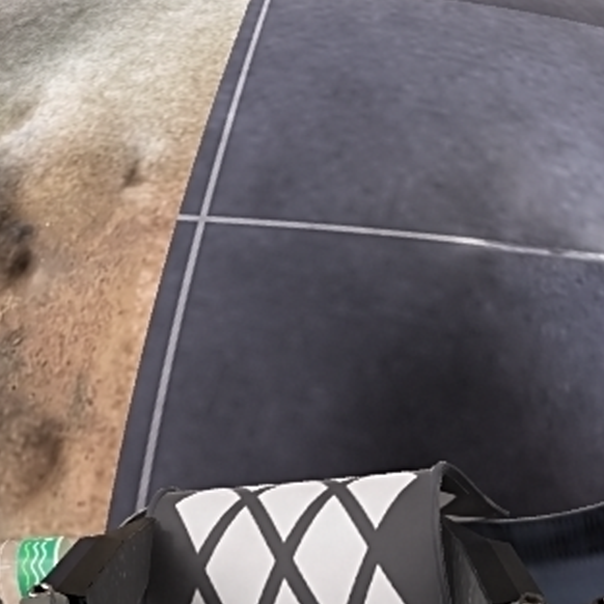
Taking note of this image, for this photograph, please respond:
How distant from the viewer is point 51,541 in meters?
0.401

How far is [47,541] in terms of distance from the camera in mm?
401

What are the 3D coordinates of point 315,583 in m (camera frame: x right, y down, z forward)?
(0.003, 0.067, 0.127)

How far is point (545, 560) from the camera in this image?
0.177 m

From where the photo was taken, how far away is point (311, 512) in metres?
0.139

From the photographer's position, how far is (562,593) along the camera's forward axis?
0.557 ft

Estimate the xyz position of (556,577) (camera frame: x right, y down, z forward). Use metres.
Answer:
(0.088, 0.096, 0.173)

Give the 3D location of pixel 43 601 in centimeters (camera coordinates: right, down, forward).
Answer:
(-4.4, 4.9, 8.1)

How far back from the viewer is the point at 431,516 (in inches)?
5.21

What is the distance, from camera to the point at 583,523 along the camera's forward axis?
176mm

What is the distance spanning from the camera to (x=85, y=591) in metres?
0.099

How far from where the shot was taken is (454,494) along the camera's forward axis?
16.8 centimetres
